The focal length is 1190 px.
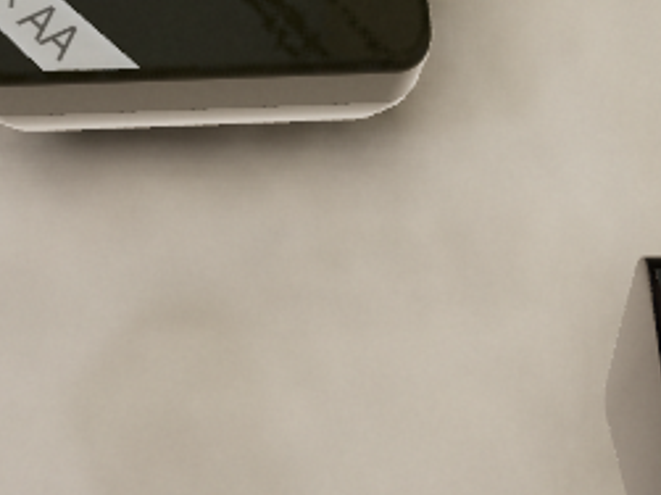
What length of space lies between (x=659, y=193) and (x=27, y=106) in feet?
0.270

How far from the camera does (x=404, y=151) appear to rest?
0.157 metres

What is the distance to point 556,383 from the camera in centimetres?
15.2

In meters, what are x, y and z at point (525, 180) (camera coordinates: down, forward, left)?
(-0.009, 0.158, -0.026)

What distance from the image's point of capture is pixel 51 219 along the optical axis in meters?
0.150

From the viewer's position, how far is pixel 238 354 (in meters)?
0.148

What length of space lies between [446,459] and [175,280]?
40mm

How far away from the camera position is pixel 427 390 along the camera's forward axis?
5.89 inches

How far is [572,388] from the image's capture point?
152 mm

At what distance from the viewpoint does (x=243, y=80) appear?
0.132 m

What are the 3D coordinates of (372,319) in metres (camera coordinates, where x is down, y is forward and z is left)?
(0.009, 0.151, -0.005)

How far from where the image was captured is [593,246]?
0.156 meters

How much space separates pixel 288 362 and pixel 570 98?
0.052m

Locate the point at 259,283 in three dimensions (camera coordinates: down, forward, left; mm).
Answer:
(4, 151, 9)

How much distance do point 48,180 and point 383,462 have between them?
0.055 m

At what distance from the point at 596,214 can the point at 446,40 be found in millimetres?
31

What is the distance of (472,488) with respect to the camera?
147mm
